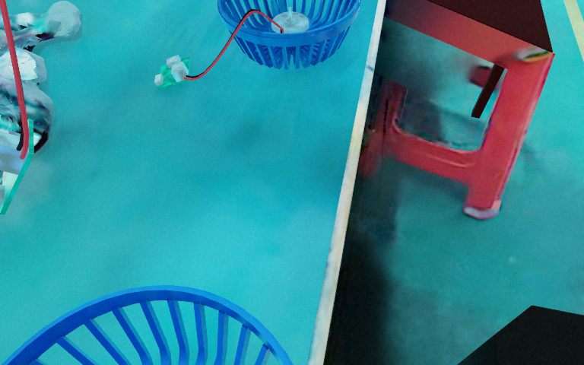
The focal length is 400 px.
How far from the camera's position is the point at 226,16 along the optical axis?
228mm

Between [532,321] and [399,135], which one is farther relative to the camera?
[399,135]

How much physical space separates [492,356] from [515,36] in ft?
1.79

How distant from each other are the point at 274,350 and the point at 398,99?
82.5 cm

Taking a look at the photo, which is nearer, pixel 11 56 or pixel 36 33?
pixel 11 56

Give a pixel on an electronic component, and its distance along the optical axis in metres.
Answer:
(16, 166), 0.104 metres

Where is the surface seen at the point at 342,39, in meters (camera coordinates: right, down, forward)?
(0.031, -0.088, 0.246)

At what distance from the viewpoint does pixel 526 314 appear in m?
0.64

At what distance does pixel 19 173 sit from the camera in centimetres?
10.5

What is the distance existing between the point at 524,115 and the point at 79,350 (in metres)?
0.90

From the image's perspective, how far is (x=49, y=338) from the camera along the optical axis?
10.8cm

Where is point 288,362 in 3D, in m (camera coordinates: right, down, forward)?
(-0.001, 0.046, 0.102)

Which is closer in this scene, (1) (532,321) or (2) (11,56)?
(2) (11,56)

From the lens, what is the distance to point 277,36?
217mm

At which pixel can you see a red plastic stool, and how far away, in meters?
(528, 61), 0.735 meters

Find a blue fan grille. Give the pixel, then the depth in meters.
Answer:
(172, 295), 0.114 meters

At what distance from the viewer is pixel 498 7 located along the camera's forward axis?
75.2 cm

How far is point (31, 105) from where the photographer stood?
215mm

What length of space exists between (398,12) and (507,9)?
0.22m

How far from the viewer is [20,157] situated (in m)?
0.10
